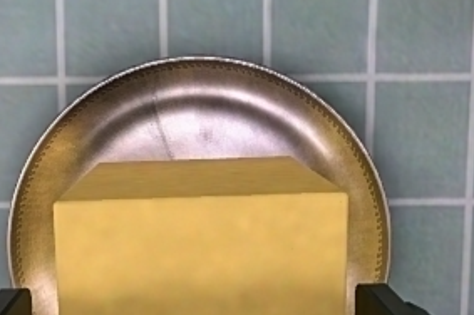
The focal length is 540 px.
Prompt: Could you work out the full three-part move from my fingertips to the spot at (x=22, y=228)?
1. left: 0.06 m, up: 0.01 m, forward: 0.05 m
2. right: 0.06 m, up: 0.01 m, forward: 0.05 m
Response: 1

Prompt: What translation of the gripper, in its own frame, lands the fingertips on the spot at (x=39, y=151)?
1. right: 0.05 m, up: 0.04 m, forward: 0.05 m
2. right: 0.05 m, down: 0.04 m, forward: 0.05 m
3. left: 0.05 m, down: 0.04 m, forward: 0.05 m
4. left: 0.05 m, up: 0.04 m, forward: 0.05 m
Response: 4

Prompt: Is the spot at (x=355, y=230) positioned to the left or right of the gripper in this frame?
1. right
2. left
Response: 1

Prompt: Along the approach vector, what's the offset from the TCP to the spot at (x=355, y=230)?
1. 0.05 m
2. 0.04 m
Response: 1

